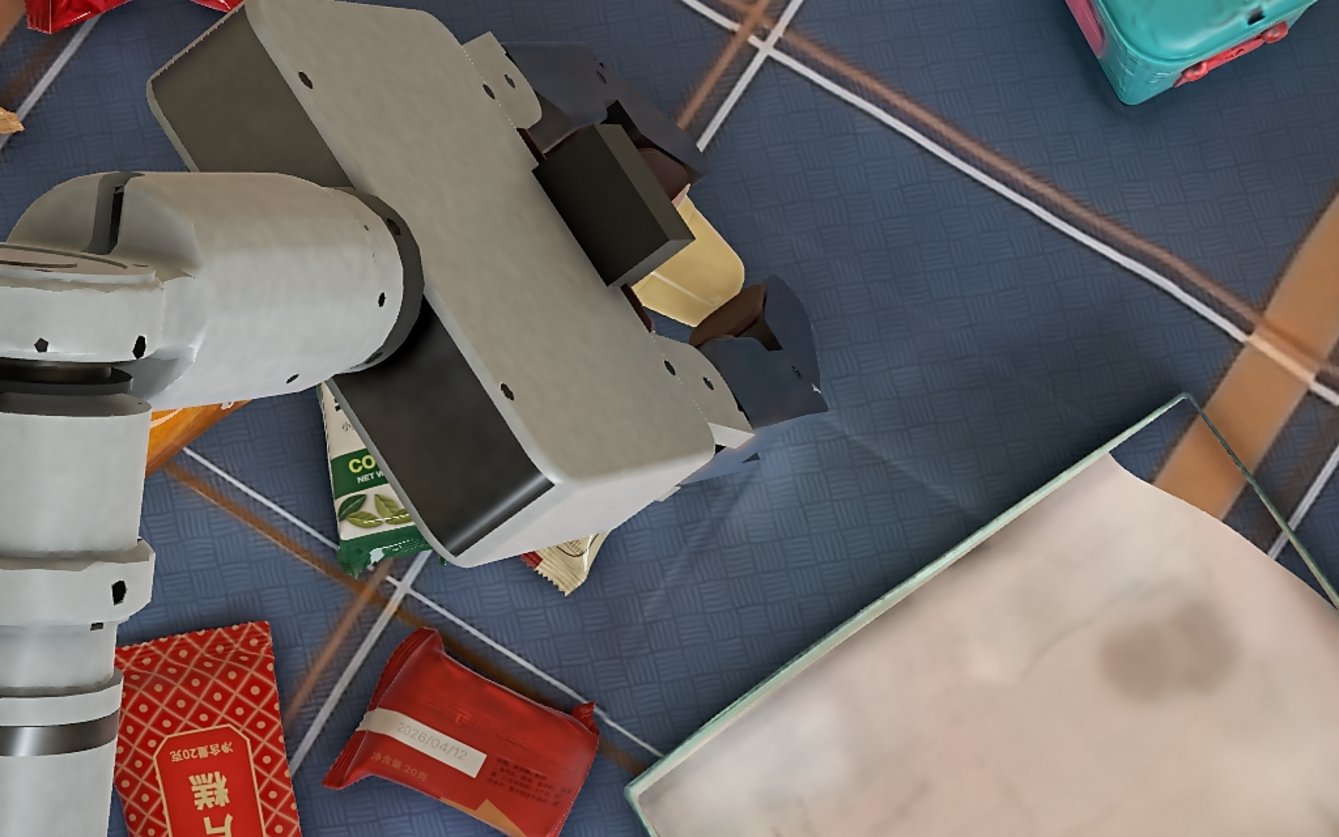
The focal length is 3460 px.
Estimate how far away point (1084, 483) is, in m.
1.18
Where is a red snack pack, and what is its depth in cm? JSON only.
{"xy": [493, 769], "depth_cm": 114.6}
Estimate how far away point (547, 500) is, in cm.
86.8
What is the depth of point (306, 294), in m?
0.80
